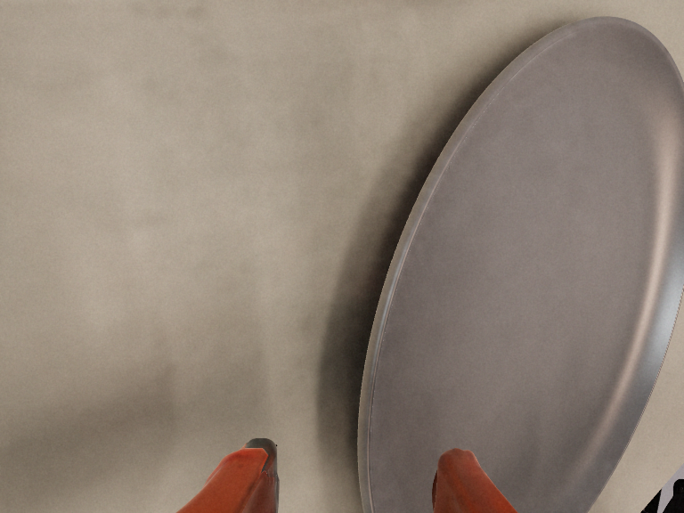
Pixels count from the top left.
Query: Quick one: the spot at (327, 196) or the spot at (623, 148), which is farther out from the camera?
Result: The spot at (623, 148).
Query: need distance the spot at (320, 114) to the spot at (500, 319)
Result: Approximately 12.6 cm.
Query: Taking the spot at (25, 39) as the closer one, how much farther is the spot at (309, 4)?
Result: Approximately 3.7 cm.
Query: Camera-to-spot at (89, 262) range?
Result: Approximately 11.5 cm.
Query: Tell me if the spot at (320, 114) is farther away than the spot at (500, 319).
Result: No.
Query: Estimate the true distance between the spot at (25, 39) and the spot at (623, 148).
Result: Approximately 25.8 cm.
